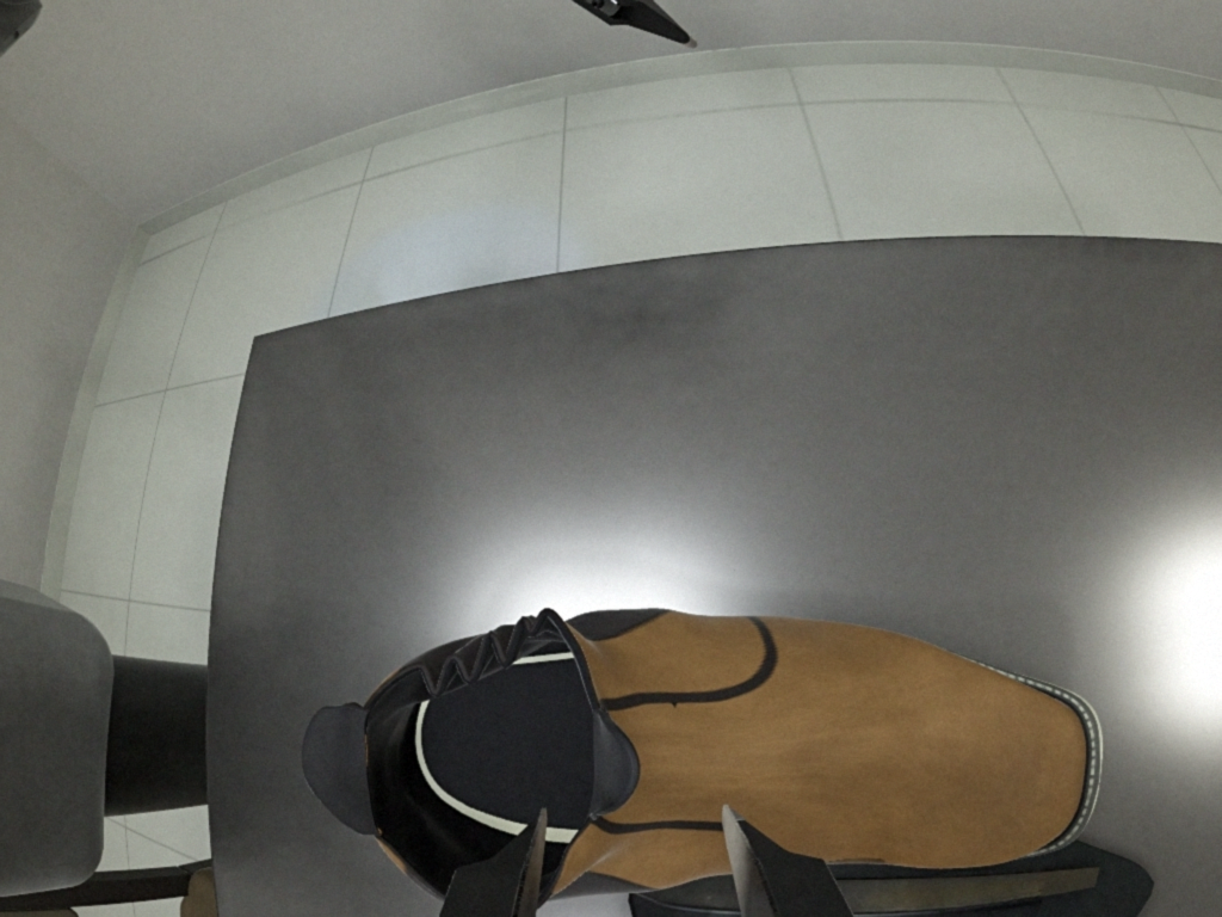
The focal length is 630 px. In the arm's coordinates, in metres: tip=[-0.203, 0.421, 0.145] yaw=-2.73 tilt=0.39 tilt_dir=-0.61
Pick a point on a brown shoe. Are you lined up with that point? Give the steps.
Brown shoe: pixel (672, 732)
Where the gripper would land: (663, 778)
Error right in the image ≈ 0.002 m
Error up in the image ≈ 0.013 m
Image right, in the arm's axes = (cos(yaw), sin(yaw)) = (cos(-2.73), sin(-2.73)) = (-0.916, -0.400)
Image up, in the arm's axes = (-sin(yaw), cos(yaw)) = (0.400, -0.916)
Move = error right · image right + error up · image up = 0.002 · (-0.916, -0.400) + 0.013 · (0.400, -0.916) = (0.003, -0.013) m
New position = tip + move = (-0.203, 0.421) + (0.003, -0.013) = (-0.200, 0.408) m
Distance to move = √(0.003² + (-0.013)²) = 0.013 m
Lined up (within 0.02 m)? 0.013 < 0.02, so yes
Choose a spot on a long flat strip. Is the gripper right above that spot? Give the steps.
Long flat strip: pixel (934, 893)
Where the gripper would land: (663, 778)
Error right in the image ≈ 0.114 m
Error up in the image ≈ -0.085 m
Image right, in the arm's axes = (cos(yaw), sin(yaw)) = (cos(-2.73), sin(-2.73)) = (-0.916, -0.400)
Image up, in the arm's axes = (-sin(yaw), cos(yaw)) = (0.400, -0.916)
Move = error right · image right + error up · image up = 0.114 · (-0.916, -0.400) + (-0.085) · (0.400, -0.916) = (-0.138, 0.032) m
New position = tip + move = (-0.203, 0.421) + (-0.138, 0.032) = (-0.341, 0.453) m
Distance to move = √((-0.138)² + 0.032²) = 0.142 m
Lined up (within 0.02 m)? 0.142 ≥ 0.02, so no
